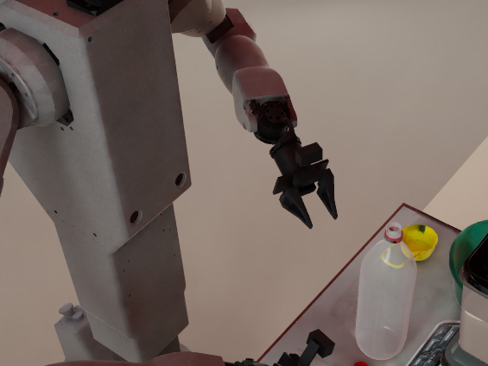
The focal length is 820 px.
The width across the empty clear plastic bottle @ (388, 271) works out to 0.10 meters.
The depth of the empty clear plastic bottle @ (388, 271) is 1.43 meters.
